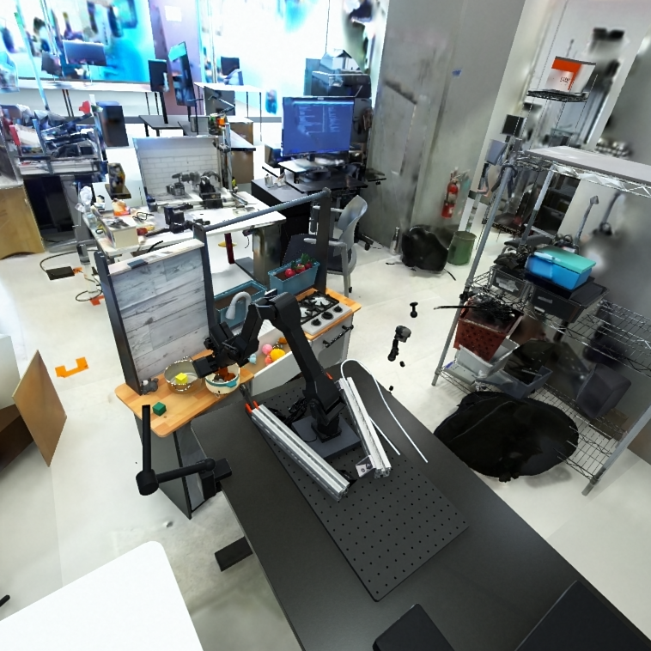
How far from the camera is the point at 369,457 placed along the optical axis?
1050mm

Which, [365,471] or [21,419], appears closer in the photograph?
[365,471]

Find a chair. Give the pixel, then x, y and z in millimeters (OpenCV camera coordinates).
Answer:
(348,217), at (155, -737, 2765)

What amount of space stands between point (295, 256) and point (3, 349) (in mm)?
1582

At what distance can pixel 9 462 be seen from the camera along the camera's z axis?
1.692 meters

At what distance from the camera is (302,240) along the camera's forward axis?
2.834 meters

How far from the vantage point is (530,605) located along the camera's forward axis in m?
0.845

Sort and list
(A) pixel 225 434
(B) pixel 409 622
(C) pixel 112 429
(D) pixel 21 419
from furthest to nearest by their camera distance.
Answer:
(C) pixel 112 429 > (D) pixel 21 419 > (A) pixel 225 434 > (B) pixel 409 622

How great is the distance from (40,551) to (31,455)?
0.485m

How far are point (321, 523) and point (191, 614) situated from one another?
81.2 cm

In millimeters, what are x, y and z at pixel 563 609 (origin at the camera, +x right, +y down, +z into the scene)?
(469, 558, 792)

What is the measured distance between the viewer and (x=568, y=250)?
1805mm

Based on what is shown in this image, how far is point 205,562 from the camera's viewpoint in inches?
59.49

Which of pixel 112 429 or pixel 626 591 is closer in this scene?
pixel 626 591

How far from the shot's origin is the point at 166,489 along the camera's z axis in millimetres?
1670

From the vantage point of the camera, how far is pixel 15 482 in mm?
1703

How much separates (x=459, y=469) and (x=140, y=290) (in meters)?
1.088

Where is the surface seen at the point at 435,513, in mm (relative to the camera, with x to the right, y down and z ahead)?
(269, 458, 984)
